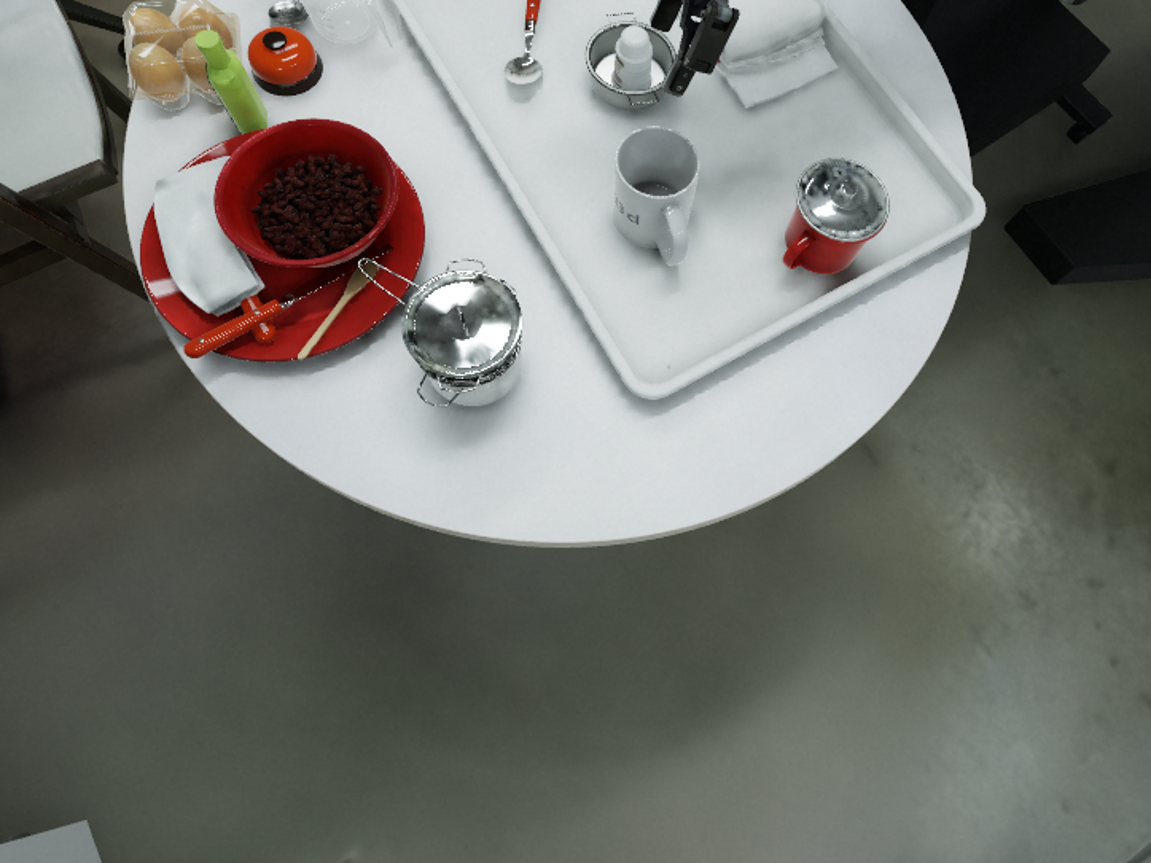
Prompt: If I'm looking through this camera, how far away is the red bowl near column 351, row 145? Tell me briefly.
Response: Around 79.9 cm.

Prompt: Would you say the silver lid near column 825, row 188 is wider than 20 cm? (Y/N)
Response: N

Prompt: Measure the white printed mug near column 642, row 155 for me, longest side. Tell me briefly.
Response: Maybe 11.9 cm.

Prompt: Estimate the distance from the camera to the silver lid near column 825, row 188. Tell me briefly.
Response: Approximately 78.8 cm.

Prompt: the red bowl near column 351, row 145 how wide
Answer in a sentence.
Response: I'd put it at 16.3 cm.

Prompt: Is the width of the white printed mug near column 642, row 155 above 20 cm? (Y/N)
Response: N

